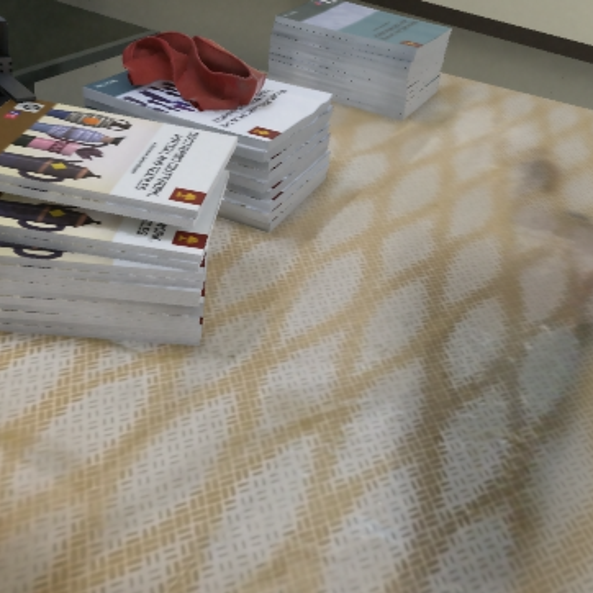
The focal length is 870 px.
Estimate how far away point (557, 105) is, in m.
1.769
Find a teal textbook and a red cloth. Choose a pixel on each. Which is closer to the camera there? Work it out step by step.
Teal textbook: at (328, 23), depth ~ 158.1 cm
Red cloth: at (228, 87), depth ~ 115.3 cm
Compare the depths: 115.3 < 158.1
Answer: red cloth
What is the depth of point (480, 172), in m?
1.418
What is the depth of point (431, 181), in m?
1.363
